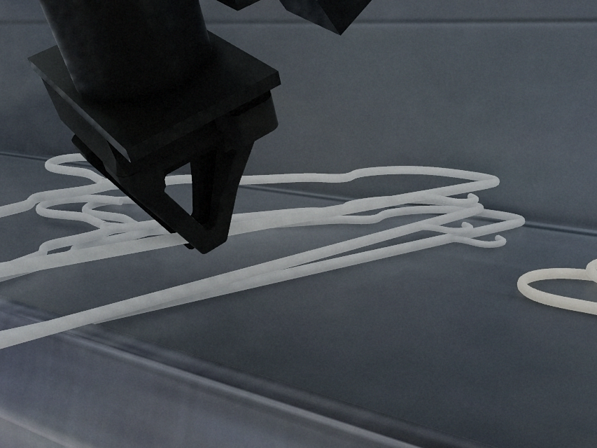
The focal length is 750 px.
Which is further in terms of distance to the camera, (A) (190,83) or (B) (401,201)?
(B) (401,201)

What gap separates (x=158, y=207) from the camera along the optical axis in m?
0.319

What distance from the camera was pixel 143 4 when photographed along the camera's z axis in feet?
0.860

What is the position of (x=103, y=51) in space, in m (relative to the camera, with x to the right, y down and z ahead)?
(-0.070, -0.062, 0.270)

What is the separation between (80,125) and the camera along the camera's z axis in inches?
12.52

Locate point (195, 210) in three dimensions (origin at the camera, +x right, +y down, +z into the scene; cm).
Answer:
(-5.0, -0.7, 36.3)

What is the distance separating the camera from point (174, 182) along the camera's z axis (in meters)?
0.481

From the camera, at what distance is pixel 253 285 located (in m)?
0.381

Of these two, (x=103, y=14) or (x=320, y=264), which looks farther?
(x=320, y=264)

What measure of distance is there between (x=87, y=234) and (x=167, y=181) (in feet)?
0.206

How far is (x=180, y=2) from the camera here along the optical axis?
0.273 metres

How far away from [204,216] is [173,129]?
0.336ft

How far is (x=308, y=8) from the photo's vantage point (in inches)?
13.01

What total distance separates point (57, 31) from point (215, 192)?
4.16 inches

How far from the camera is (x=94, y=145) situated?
310 millimetres

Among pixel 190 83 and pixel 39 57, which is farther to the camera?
pixel 39 57

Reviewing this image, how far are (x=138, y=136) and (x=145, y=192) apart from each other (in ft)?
0.148
